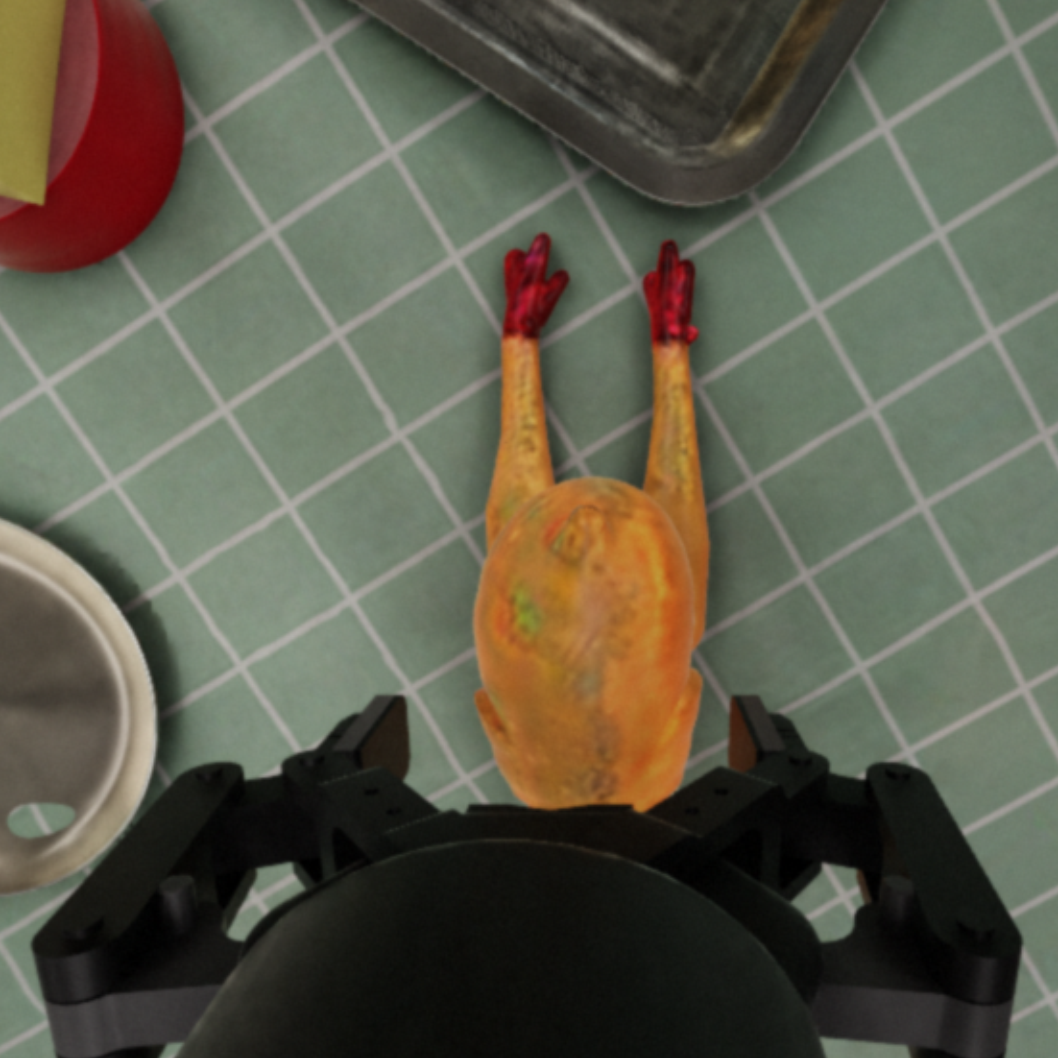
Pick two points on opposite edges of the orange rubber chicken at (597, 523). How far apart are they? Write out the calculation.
Actual size ≈ 7.3 cm
Opposite edges: (486, 518), (708, 529)
Size in the image = √((708 − 486)² + (529 − 518)²) = 222 px
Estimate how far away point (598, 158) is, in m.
0.241
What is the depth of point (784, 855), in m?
0.161
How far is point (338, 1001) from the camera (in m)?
0.063
